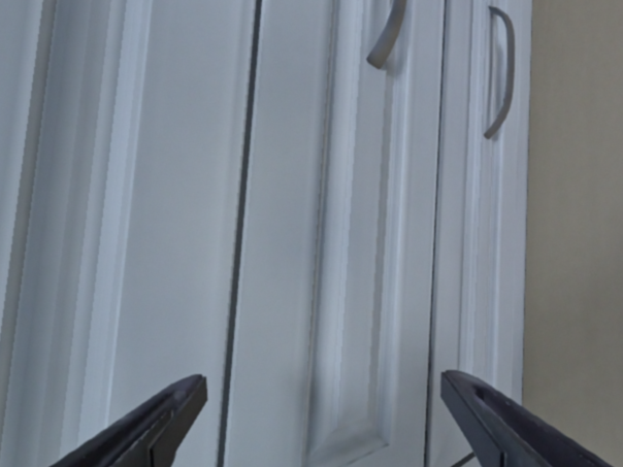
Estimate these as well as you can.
more remote of pixel (233, 41) and pixel (345, 326): pixel (345, 326)
more distant: pixel (162, 109) or pixel (503, 355): pixel (503, 355)
depth at pixel (141, 35): 137 millimetres
depth of pixel (268, 149): 172 millimetres
viewer distance to pixel (418, 389): 252 millimetres
Euclidean distance pixel (233, 41) to pixel (418, 389): 273 millimetres
